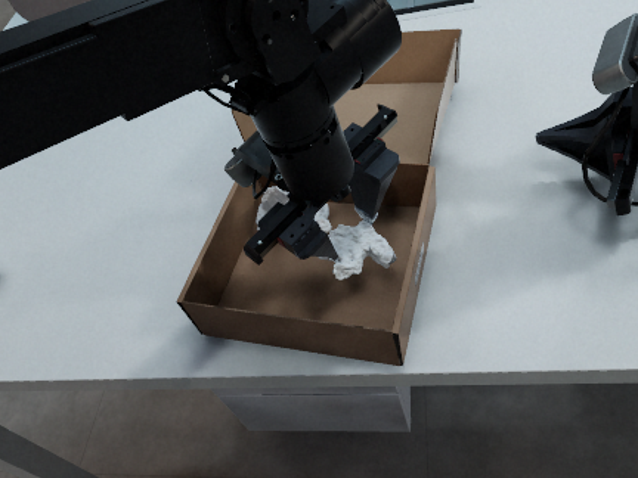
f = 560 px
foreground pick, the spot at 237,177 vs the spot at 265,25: The spot at 265,25.
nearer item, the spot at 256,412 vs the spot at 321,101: The spot at 321,101.
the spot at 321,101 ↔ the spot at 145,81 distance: 0.12 m.
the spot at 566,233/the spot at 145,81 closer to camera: The spot at 145,81.
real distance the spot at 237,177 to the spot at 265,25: 0.20 m.
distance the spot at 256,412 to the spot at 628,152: 0.87 m.
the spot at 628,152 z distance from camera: 0.47 m.
